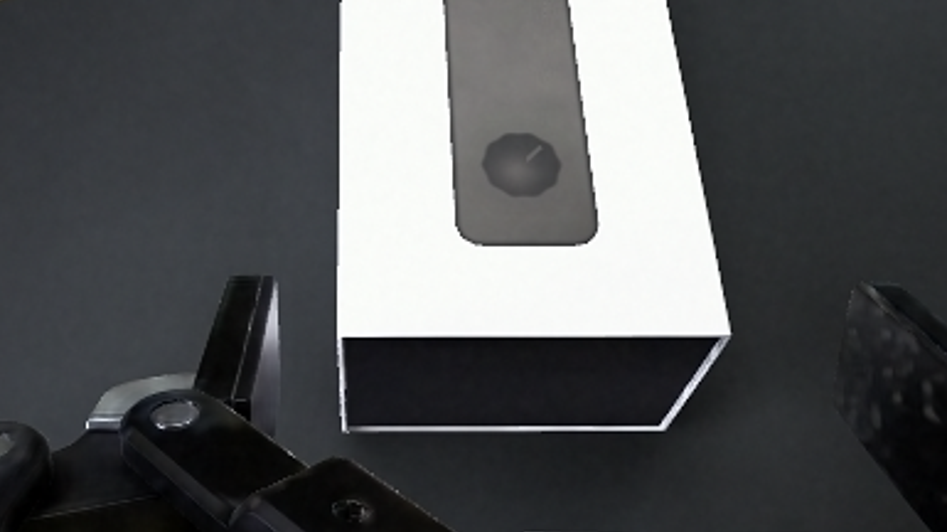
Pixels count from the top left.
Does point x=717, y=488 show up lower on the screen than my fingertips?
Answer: yes
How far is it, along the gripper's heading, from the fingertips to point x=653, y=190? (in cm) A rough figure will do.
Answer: 2 centimeters
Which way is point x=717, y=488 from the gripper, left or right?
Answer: right
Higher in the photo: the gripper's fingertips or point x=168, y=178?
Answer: point x=168, y=178
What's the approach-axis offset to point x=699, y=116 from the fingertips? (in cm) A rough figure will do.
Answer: 9 centimeters
